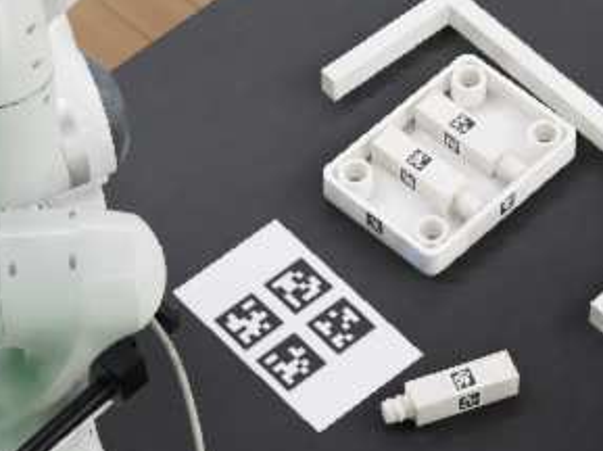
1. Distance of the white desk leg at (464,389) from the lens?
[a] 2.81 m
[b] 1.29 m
[a] 2.81 m
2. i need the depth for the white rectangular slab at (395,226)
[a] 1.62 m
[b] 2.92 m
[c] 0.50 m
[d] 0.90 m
[b] 2.92 m
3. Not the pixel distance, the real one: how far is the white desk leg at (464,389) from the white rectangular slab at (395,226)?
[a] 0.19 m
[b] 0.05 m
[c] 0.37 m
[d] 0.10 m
[a] 0.19 m
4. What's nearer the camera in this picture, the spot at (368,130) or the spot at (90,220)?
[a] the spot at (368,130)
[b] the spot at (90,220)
[b] the spot at (90,220)
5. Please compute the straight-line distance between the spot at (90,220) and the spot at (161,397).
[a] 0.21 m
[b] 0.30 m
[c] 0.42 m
[c] 0.42 m
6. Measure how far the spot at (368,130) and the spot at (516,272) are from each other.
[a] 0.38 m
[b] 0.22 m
[b] 0.22 m
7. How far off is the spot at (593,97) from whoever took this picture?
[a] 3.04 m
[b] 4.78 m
[a] 3.04 m
